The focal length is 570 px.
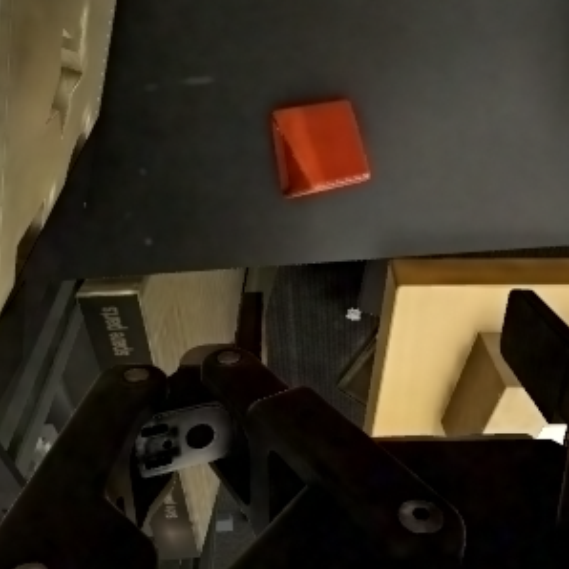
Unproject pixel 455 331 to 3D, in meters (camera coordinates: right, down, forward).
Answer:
(0.101, 0.028, 0.336)

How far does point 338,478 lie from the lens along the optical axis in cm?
8.1

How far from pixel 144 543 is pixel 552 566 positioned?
54 millimetres

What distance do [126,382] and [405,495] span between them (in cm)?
5.9

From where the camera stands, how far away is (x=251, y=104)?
0.276m

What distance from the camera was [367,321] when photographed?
136.2 centimetres

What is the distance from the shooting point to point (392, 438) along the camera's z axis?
0.101m

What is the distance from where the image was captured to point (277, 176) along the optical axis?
0.988 ft

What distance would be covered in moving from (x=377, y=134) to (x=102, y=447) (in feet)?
0.758

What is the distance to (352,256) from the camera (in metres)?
0.335

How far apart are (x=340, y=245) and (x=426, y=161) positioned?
67 mm

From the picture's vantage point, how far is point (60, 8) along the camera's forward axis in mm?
164

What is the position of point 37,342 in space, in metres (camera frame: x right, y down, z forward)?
(-0.159, 0.038, 0.375)

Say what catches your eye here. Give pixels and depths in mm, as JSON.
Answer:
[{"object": "red block", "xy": [321, 165], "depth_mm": 260}]

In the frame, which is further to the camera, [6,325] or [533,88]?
[533,88]

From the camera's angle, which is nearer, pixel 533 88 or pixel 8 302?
pixel 8 302

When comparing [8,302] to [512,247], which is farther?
[512,247]

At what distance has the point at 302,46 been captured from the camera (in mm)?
260
